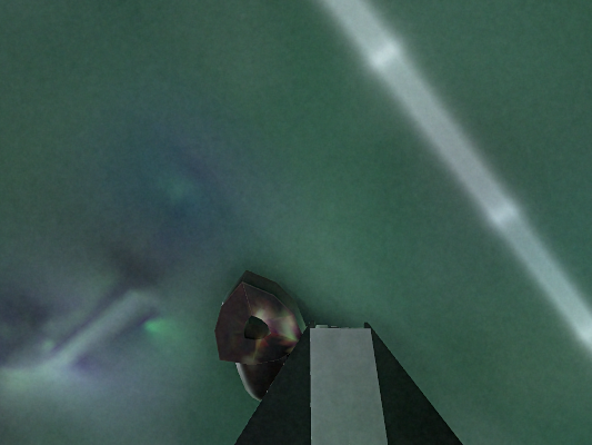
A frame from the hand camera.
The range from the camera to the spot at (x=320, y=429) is 7.4 centimeters.
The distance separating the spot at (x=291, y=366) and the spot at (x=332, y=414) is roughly 1.2 centimeters.
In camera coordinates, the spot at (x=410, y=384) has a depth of 8.1 centimeters.
